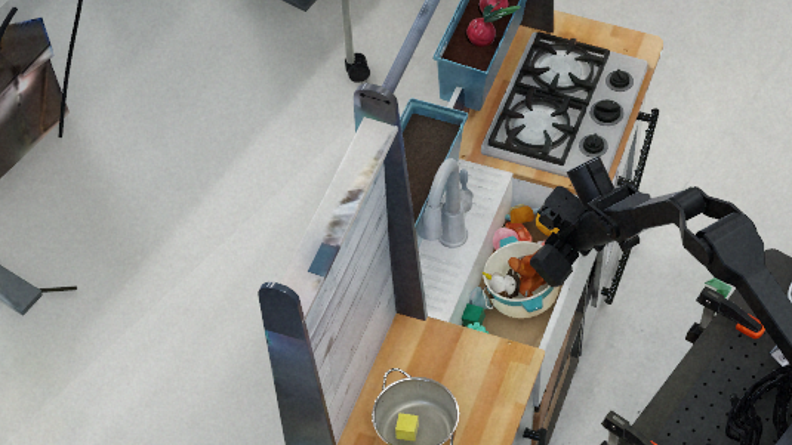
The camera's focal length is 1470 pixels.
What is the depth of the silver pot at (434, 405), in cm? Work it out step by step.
Real span ≈ 13.1 cm
Edge pixels: (373, 407), (455, 433)
Span in the image = √((455 − 373)² + (433 − 407)²) = 86 px
Distance from the camera = focal length × real span / span in the image = 1470 × 13.1 / 86 = 223.9 cm
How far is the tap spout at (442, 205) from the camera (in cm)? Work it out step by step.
Real span ≈ 12.7 cm
Edge pixels: (432, 240), (456, 161)
Span in the image = √((456 − 432)² + (240 − 161)²) = 83 px
Distance from the camera = focal length × real span / span in the image = 1470 × 12.7 / 83 = 224.9 cm
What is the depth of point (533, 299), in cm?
238.9
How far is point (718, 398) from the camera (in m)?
2.088
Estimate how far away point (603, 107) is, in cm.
253.0
